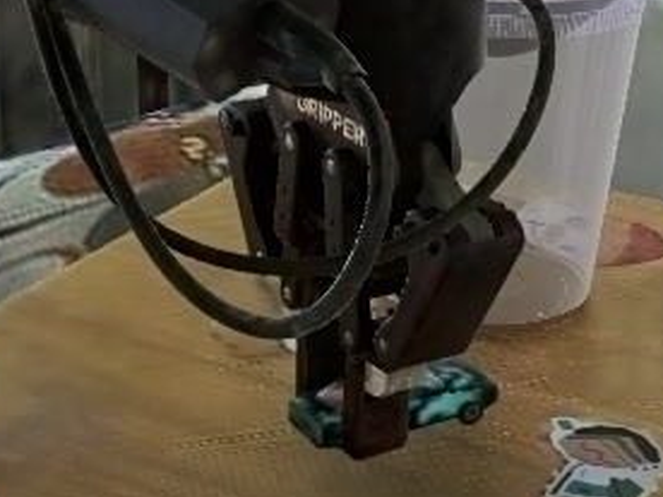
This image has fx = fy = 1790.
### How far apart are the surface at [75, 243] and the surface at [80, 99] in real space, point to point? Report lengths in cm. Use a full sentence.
The vector from the surface at [75, 243] to the surface at [80, 99] has a length of 121.9 cm.

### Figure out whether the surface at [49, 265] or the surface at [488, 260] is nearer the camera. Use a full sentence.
Out of the surface at [488, 260] and the surface at [49, 265], closest to the camera is the surface at [488, 260].

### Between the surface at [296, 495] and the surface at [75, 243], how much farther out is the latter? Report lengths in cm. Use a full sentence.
Seen from the camera, the surface at [75, 243] lies further off than the surface at [296, 495] by about 107.7 cm.

